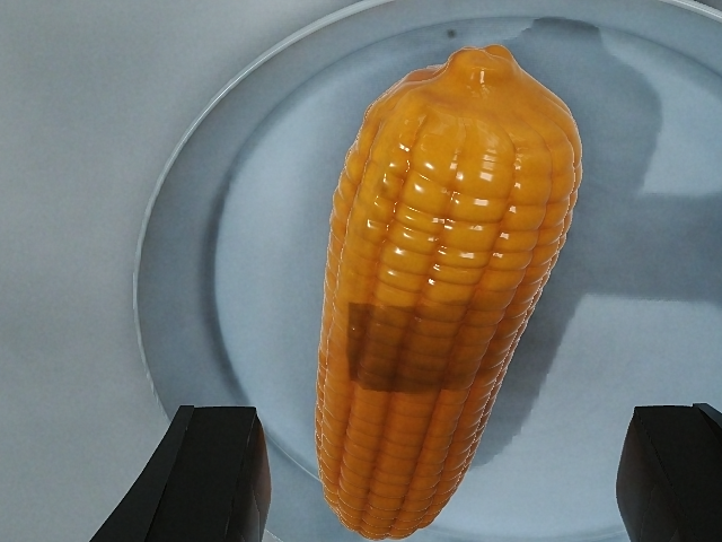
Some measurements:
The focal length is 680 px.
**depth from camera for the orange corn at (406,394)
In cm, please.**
13.8 cm, roughly.

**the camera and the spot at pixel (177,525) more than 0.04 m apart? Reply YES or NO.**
YES

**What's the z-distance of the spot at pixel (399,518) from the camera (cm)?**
Maybe 16.3 cm.

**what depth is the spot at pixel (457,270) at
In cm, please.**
It's about 11.8 cm away.

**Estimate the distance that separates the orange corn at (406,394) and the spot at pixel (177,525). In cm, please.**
I get 6.1 cm.

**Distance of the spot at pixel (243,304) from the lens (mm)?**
186 mm.

